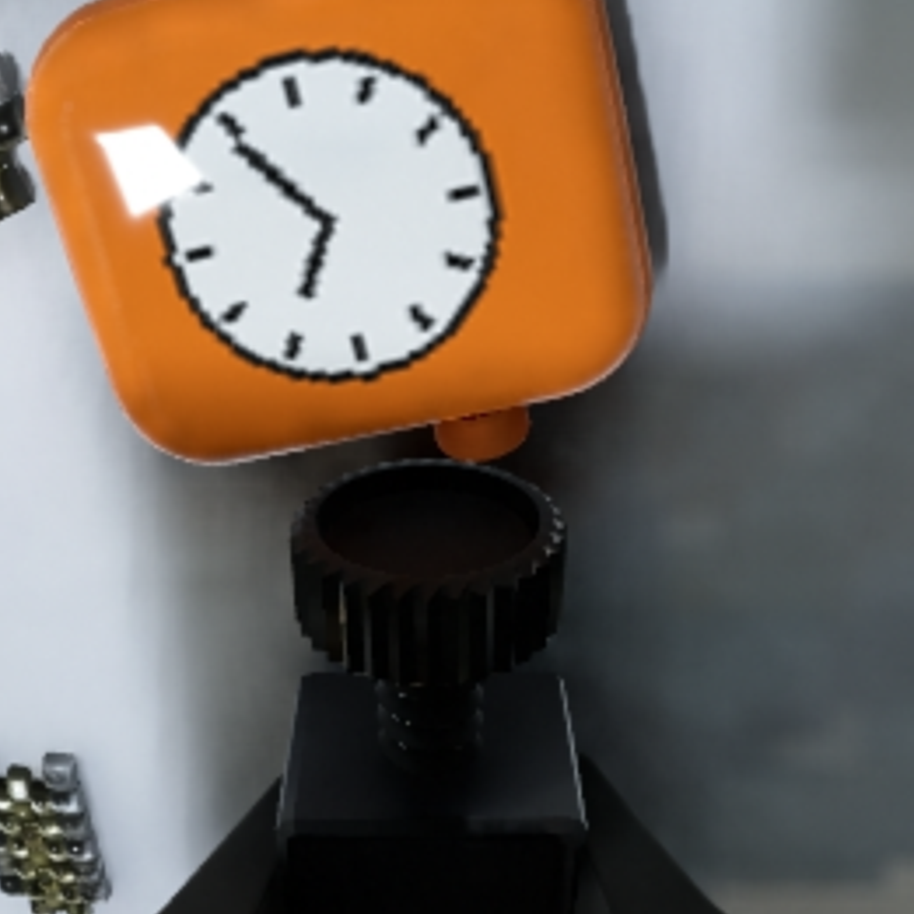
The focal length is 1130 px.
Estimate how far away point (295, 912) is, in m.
0.086
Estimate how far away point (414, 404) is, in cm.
7.8
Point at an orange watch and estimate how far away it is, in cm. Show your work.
Pixel: (250, 180)
Opposite edges: (73, 273), (629, 145)
Size in the image = √((629 − 73)² + (273 − 145)²) = 571 px
True size ≈ 3.8 cm
Distance from the camera = focal length × true size / size in the image = 1130 × 3.8 / 571 = 7.5 cm
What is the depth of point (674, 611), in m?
0.100
